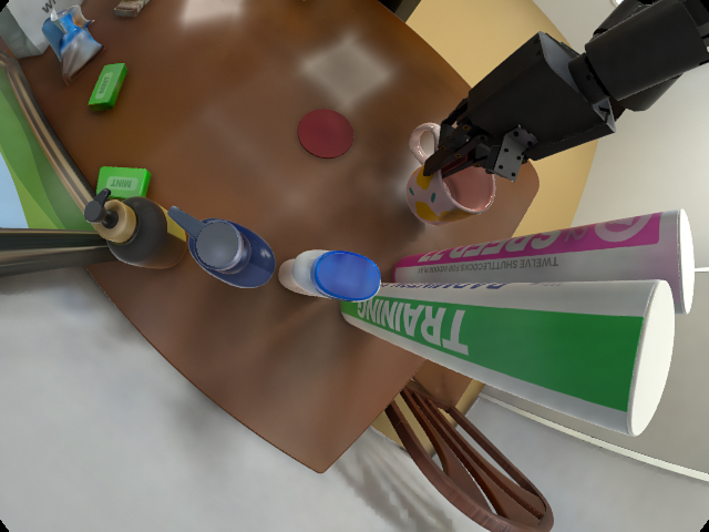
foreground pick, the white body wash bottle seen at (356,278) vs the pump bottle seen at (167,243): the white body wash bottle
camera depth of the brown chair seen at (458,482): 0.376 m
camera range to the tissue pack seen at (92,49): 0.293 m
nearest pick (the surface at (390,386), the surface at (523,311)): the surface at (523,311)
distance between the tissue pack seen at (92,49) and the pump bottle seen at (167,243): 0.463 m
